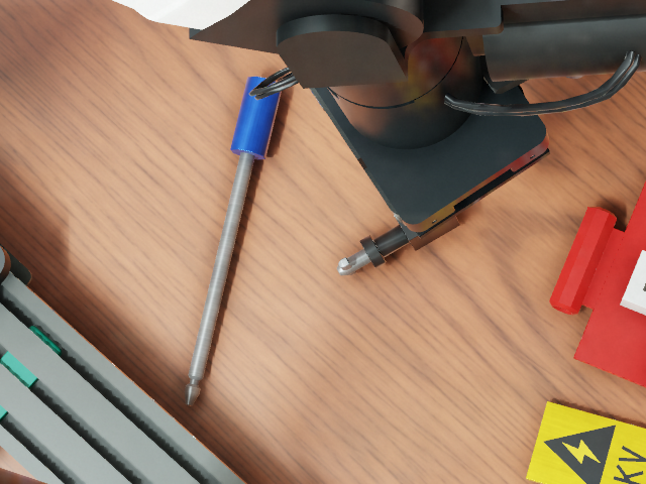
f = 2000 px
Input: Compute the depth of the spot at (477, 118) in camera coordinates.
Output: approx. 76.7 cm
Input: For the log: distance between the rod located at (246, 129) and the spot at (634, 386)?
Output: approx. 21.3 cm
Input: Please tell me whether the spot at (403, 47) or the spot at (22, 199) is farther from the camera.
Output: the spot at (22, 199)
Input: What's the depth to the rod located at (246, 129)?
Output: approx. 93.0 cm
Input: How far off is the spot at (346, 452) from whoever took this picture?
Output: approx. 90.8 cm
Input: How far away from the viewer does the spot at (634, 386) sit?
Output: approx. 89.8 cm
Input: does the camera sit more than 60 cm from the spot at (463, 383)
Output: yes
